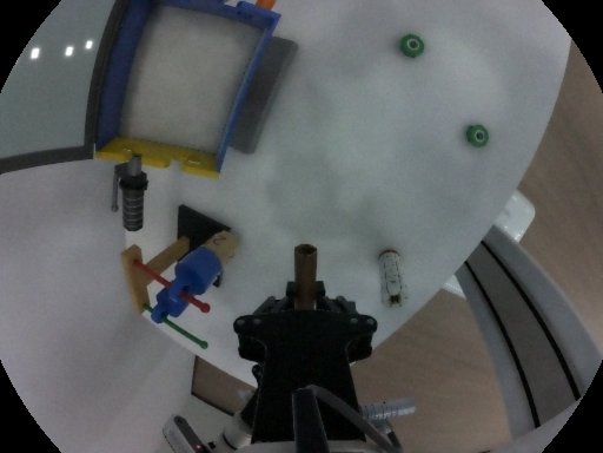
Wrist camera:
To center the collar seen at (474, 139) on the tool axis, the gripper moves 19.4 centimeters right and 15.1 centimeters up.
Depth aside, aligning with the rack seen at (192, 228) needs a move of 18.2 centimeters left and 1.7 centimeters up.
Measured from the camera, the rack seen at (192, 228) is 34.4 centimeters away.
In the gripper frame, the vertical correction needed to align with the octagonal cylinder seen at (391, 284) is 1.2 centimeters down.
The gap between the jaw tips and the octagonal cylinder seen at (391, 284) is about 9.7 centimeters.
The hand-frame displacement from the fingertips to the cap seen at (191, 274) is 13.3 centimeters left, 1.1 centimeters down and 4.4 centimeters forward.
